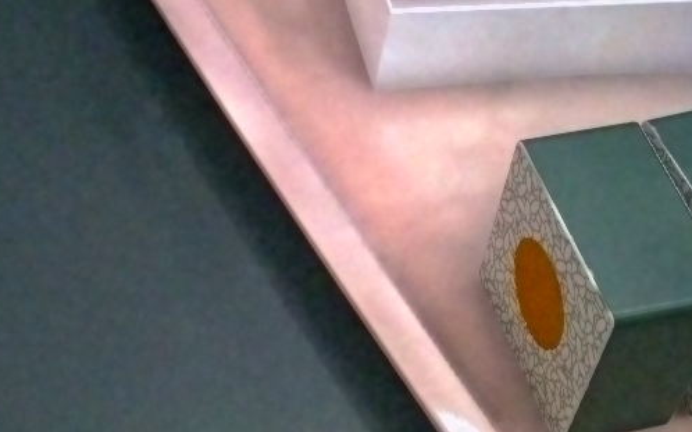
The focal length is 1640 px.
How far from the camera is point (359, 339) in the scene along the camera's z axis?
28.9 centimetres

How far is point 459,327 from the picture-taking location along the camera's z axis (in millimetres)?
291

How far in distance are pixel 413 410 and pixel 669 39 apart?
97mm

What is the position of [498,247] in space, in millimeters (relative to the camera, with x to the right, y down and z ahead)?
(26, 5, 286)

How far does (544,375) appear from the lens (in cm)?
27.7

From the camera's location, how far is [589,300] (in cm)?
25.4

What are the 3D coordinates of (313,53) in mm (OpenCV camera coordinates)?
(-6, -32, 328)

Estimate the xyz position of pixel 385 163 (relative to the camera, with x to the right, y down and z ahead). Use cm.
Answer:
(0.7, -1.0, 31.2)

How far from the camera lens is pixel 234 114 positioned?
302 mm

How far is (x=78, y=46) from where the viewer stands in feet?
1.06

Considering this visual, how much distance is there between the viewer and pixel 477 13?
311mm

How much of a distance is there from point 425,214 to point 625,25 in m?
0.06

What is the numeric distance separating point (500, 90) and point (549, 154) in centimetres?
6.0

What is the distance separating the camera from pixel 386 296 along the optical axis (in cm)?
28.0

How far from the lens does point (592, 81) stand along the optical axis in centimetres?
33.0
